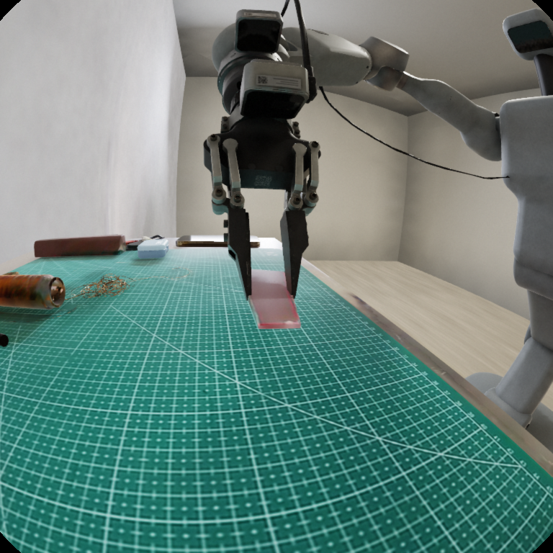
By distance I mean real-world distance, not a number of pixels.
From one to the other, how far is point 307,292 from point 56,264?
1.211 ft

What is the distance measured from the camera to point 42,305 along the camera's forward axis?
15.1cm

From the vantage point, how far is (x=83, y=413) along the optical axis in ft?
0.261

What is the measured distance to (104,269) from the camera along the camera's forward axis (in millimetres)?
285

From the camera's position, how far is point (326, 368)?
0.436 feet

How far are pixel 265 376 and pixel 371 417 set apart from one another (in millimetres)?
56

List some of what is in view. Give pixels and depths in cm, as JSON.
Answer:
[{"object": "thin copper wire", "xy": [125, 283], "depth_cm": 23.2}, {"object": "pale blue earbud case", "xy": [146, 251], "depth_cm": 34.5}, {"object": "black phone", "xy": [212, 240], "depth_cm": 46.9}, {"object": "long reddish-brown bar", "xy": [95, 243], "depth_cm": 35.1}, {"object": "copper-wound tube", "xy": [43, 298], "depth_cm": 15.0}]

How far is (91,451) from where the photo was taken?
0.063 metres

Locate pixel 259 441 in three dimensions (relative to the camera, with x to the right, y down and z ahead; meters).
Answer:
(-0.006, 0.062, 0.084)

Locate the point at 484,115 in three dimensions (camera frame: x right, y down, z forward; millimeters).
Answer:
(496, -383, 389)

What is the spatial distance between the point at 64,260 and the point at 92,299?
222mm

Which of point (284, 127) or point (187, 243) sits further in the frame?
point (187, 243)

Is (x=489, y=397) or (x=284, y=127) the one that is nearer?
(x=284, y=127)

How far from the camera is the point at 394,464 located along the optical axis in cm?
7.1

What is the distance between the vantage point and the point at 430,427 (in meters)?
0.086

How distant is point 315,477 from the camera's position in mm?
69

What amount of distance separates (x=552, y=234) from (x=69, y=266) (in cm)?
84.2

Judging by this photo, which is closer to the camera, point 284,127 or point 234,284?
point 284,127
